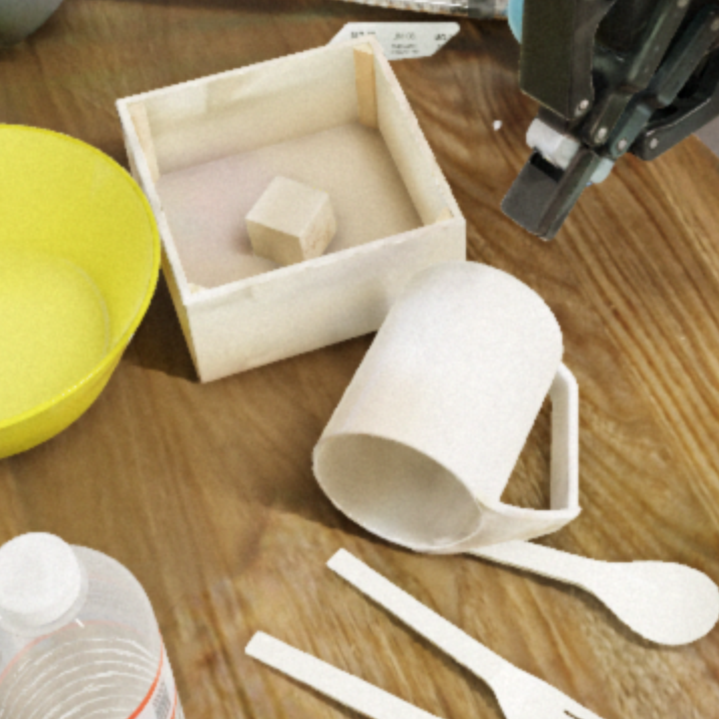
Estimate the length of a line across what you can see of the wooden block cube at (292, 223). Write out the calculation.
Physical span: about 4.3 cm
Opposite edges: (251, 209), (331, 237)
Apparent span = sqrt((331 - 251)^2 + (237 - 209)^2) = 85 px
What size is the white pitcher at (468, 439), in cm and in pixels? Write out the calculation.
Physical span: about 12.0 cm
Opposite edges: (409, 548), (544, 303)
Apparent span = sqrt((544 - 409)^2 + (548 - 303)^2) = 280 px
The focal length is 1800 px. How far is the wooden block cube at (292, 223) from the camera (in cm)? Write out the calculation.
Distance = focal length * physical span / apparent span = 1800 * 4.3 / 85 = 91.1 cm
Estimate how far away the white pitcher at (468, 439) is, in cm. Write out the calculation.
Distance = focal length * physical span / apparent span = 1800 * 12.0 / 280 = 77.1 cm
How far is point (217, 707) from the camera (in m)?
0.727
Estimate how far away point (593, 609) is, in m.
0.759
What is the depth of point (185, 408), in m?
0.823
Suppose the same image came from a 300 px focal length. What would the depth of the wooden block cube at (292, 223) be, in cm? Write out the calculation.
Distance = focal length * physical span / apparent span = 300 * 4.3 / 85 = 15.2 cm
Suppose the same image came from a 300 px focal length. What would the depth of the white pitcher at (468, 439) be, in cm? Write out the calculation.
Distance = focal length * physical span / apparent span = 300 * 12.0 / 280 = 12.9 cm
